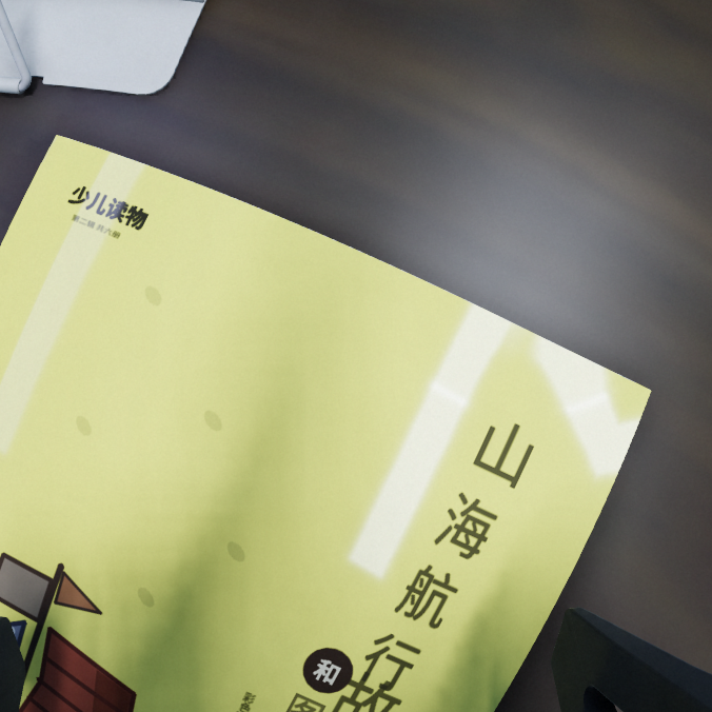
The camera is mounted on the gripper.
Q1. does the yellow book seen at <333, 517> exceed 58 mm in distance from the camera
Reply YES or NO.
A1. YES

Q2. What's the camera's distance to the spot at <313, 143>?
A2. Around 164 mm.

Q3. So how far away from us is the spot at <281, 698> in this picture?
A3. 138 mm from the camera.

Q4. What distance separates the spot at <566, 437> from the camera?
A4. Somewhere near 144 mm.

